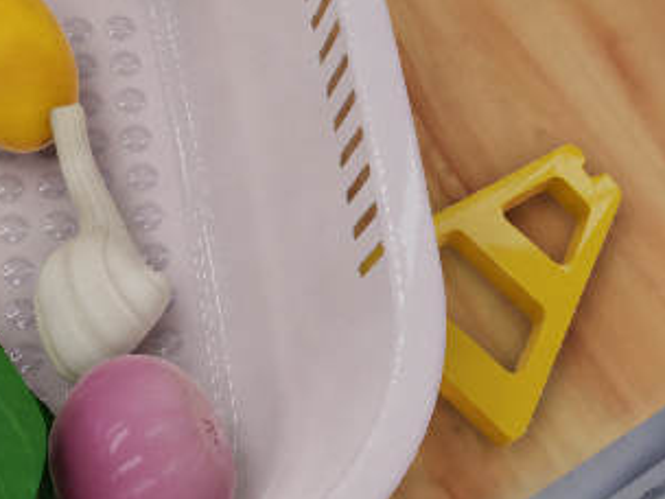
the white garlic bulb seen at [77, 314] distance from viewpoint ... 464 mm.
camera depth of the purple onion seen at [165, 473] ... 415 mm.
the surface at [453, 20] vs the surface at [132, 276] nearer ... The surface at [132, 276].
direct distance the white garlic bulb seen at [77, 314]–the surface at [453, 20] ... 240 mm.
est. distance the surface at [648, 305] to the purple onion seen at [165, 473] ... 248 mm.
